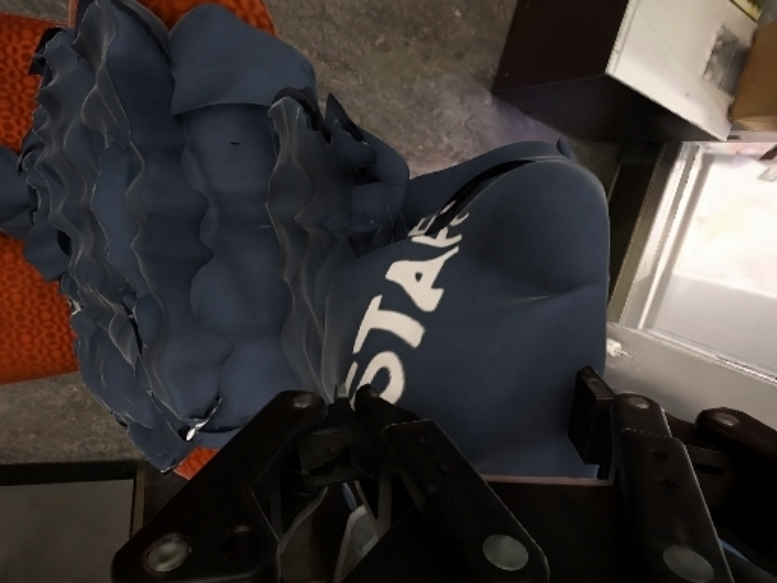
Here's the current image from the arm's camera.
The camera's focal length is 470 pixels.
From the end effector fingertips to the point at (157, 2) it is 33 cm.
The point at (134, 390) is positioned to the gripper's left.
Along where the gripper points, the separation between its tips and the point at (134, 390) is 20 cm.
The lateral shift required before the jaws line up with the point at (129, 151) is 20 cm left.
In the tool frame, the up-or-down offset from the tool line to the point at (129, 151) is 7 cm up.
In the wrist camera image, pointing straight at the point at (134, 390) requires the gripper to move down.
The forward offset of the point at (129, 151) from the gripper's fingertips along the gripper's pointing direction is 16 cm.
